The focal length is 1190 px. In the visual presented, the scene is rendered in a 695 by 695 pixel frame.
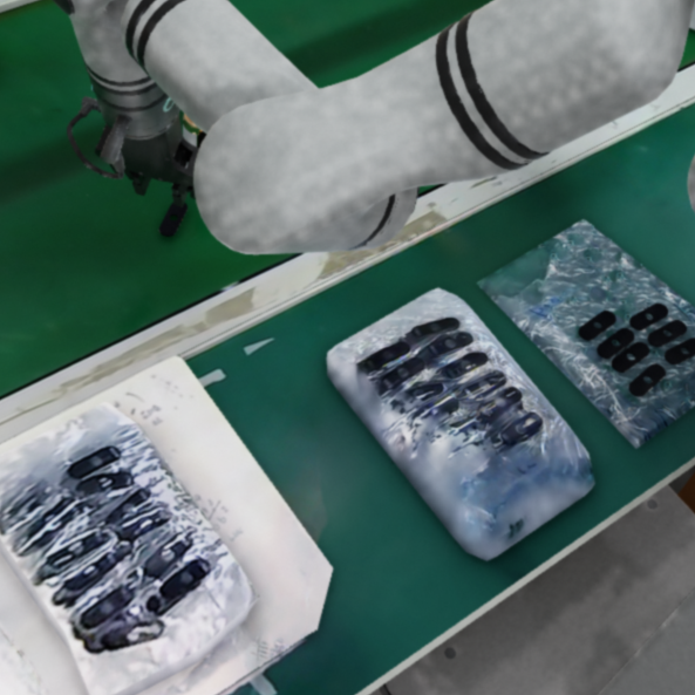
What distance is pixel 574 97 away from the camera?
476mm

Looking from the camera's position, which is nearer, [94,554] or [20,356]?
[94,554]

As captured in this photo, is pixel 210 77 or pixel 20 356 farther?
pixel 20 356

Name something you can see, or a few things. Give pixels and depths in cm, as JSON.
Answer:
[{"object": "clear plastic sheet", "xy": [557, 270], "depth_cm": 108.0}]

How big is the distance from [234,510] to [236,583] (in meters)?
0.074

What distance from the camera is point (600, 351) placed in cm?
103.2

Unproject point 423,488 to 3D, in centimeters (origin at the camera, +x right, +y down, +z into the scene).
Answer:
(5.9, 10.9, 93.5)

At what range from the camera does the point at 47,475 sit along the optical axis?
2.839 feet

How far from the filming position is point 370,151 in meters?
0.511

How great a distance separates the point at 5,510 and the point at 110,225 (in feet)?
1.006

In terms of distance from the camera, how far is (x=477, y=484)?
0.911m

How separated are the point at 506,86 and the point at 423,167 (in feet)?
0.174

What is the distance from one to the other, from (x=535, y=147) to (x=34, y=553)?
0.501 meters

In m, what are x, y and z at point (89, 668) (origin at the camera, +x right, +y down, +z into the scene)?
(-0.171, 0.212, 0.807)

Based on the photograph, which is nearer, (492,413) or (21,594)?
(21,594)

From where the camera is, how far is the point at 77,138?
1109 millimetres

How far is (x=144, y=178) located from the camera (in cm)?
96.4

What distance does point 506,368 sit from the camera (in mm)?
970
